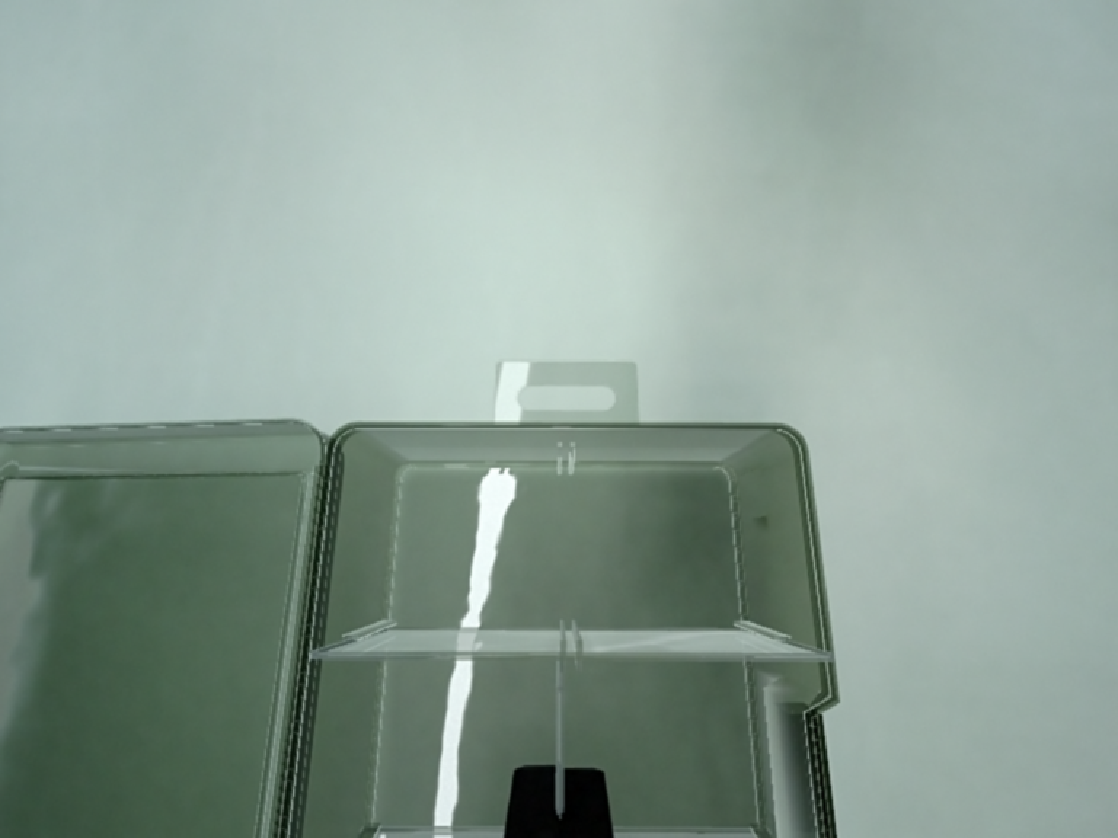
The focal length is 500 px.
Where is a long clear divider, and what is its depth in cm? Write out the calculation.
Pixel: (676, 646)
Endpoints: (324, 645), (811, 645)
Apparent size = 811 - 324 = 487 px
Real size ~ 11.4 cm
Distance from the camera = focal length * real size / apparent size = 500 * 11.4 / 487 = 11.7 cm
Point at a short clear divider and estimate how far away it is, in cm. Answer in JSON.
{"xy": [562, 725], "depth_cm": 8.9}
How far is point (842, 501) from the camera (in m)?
0.16
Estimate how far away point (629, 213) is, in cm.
18.8
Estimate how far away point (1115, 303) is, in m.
0.18
